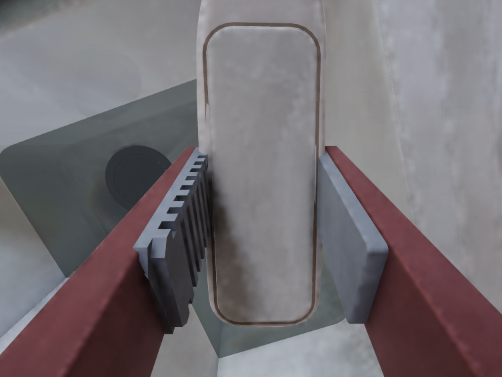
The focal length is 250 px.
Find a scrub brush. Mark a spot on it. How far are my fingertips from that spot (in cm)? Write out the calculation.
Where the fingertips would meet: pixel (262, 177), depth ≈ 7.5 cm
Scrub brush: pixel (267, 1), depth ≈ 6.0 cm
Ahead = object depth − fingertip depth = 6.0 − 7.5 = -1.5 cm
Right of the fingertips ≈ 0.1 cm
Down from the fingertips ≈ -4.2 cm
Straight-line distance = √(ahead² + right² + down²) = √((-1.5)² + 0.1² + (-4.2)²) = 4.5 cm
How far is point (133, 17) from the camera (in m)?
0.154
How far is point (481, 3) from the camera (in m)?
0.118
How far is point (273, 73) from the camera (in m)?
0.062
